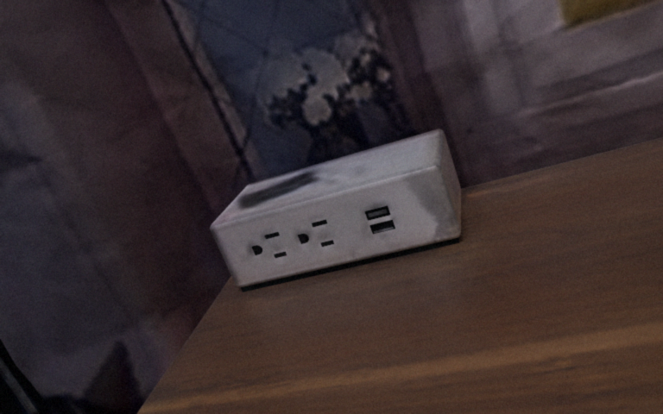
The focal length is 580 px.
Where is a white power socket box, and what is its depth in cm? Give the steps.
Location: (382, 202)
Edge pixels: (221, 252), (459, 182)
Apparent size = sqrt((459 - 221)^2 + (252 - 182)^2) = 248 px
True size: about 14.4 cm
Distance = focal length * true size / apparent size = 580 * 14.4 / 248 = 33.7 cm
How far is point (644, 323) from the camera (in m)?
0.209
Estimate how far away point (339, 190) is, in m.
0.315
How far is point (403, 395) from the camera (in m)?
0.220
